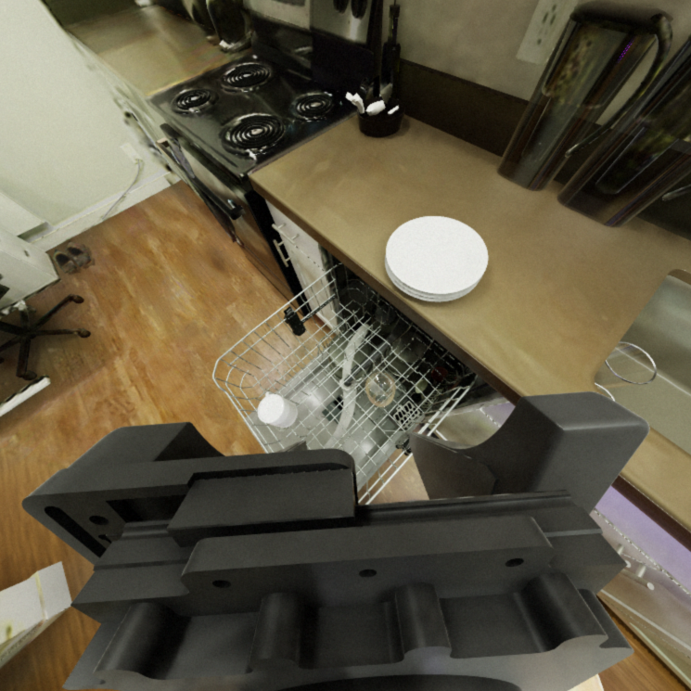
Operator: What is the depth value of the point at <441, 206>? Tell me briefly.
Robot: The point at <441, 206> is at a depth of 21.9 inches.
Operator: Taking depth into account, what's the distance between the white mug at pixel <278, 410> and the water pitcher at pixel <617, 27>? Answer in a sentence.
Robot: The white mug at pixel <278, 410> and the water pitcher at pixel <617, 27> are 37.9 inches apart.
Operator: I need the actual distance from the dishwasher rack at pixel <292, 319> to the white plate at pixel <444, 260>, not the on-screen one. Answer in a sentence.
Robot: As the crow flies, the dishwasher rack at pixel <292, 319> to the white plate at pixel <444, 260> is 18.0 inches.
Operator: For this image, determine the depth of the white plate at pixel <444, 260>. Answer in a sentence.
Robot: The distance between the lens and the white plate at pixel <444, 260> is 18.0 inches.
Operator: How much farther than the white mug at pixel <278, 410> is the dishwasher rack at pixel <292, 319> from the camera? Answer in a sentence.
Robot: The front-to-back separation from the white mug at pixel <278, 410> back to the dishwasher rack at pixel <292, 319> is 3.7 inches.
Operator: Is the water pitcher at pixel <617, 27> at a shallower depth than the black container at pixel <381, 117>? Reply YES or NO.
Robot: YES
Operator: Depth estimate for the point at <329, 209>, please. Answer in a sentence.
Robot: The point at <329, 209> lies at roughly 22.9 inches from the camera.
Operator: What is the direct line distance between the black container at pixel <381, 117> and the point at <441, 206>? Answer in a sentence.
Robot: The estimated distance from the point at <441, 206> to the black container at pixel <381, 117> is 17.9 inches.
